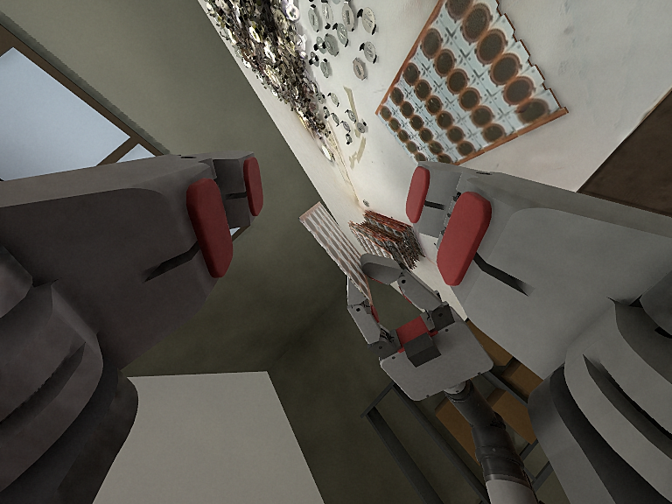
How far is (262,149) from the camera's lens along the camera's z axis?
1459 millimetres

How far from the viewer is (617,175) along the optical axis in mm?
703

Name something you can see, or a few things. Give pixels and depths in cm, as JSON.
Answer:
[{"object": "filled board", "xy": [368, 248], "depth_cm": 53.2}]

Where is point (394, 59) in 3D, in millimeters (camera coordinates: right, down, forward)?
(58, -193, 196)

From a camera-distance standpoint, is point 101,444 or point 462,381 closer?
point 101,444

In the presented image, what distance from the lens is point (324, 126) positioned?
0.385 metres

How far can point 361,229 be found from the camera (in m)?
0.497

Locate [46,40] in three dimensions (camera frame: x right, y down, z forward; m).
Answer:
(-1.151, -0.841, 0.780)

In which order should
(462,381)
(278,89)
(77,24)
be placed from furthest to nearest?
1. (77,24)
2. (278,89)
3. (462,381)

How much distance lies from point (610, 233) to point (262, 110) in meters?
1.704

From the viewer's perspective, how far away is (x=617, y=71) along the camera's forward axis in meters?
0.110

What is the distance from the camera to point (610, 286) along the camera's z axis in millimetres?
35

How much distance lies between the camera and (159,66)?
0.977m

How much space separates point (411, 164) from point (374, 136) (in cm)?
7.5

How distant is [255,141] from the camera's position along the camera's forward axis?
4.618ft

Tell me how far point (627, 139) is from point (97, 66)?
2.069 m

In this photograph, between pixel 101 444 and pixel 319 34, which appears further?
pixel 319 34

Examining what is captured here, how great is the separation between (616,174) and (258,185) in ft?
4.025
